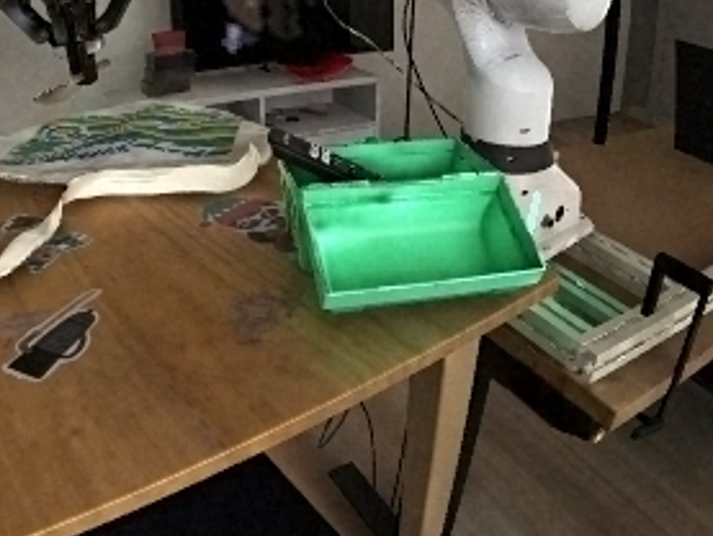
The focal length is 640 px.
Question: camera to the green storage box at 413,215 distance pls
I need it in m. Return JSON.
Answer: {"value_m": 0.410}

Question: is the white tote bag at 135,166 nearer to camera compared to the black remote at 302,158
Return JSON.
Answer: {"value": false}

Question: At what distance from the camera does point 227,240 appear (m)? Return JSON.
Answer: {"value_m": 0.452}

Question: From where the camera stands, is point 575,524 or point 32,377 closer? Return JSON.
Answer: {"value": "point 32,377"}

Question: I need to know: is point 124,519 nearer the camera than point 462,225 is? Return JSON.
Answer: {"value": false}

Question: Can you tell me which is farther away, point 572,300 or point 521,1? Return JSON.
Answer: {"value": "point 572,300"}

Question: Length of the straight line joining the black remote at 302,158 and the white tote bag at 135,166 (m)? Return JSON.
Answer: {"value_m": 0.221}

